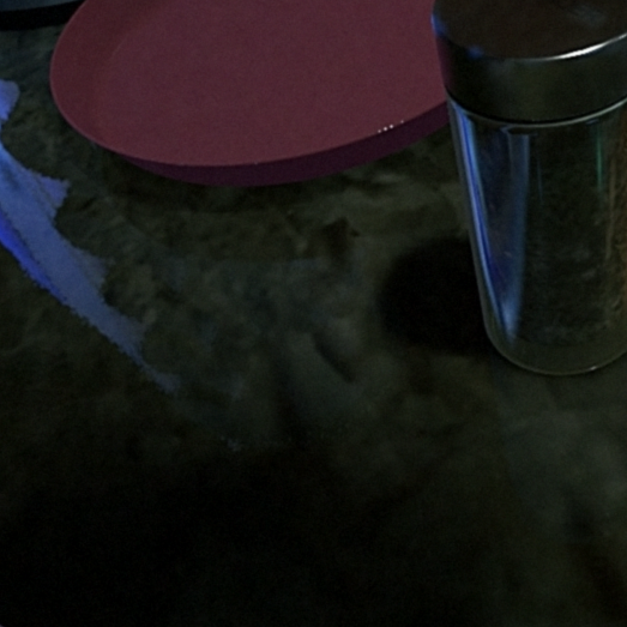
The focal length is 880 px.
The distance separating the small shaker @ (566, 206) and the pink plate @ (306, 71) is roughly 18.4 centimetres.
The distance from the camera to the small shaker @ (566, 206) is 17.6 centimetres.
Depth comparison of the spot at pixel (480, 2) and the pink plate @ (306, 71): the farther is the pink plate @ (306, 71).
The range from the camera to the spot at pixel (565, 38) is 15.5 centimetres.
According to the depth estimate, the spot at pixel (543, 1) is 16.5 centimetres from the camera.
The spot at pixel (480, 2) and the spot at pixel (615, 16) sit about 2.7 centimetres from each other.
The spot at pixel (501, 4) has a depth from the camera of 16.8 centimetres.
